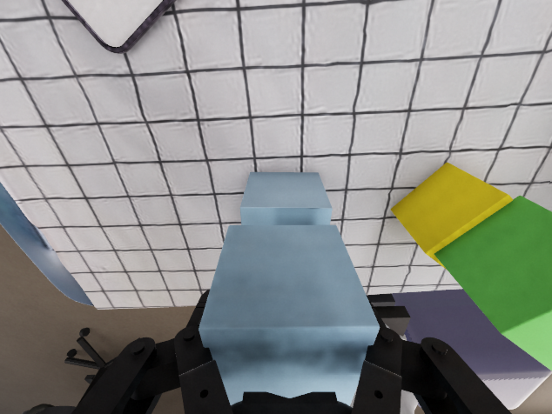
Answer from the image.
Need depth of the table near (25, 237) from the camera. Approx. 0.285 m
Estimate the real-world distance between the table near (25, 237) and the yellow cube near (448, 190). Approx. 0.476 m
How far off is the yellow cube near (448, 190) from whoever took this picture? Approx. 0.206 m
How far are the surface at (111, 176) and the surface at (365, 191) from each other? Approx. 0.267 m
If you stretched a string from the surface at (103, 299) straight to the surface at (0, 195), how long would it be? Approx. 0.180 m
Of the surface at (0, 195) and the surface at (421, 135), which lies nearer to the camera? The surface at (421, 135)
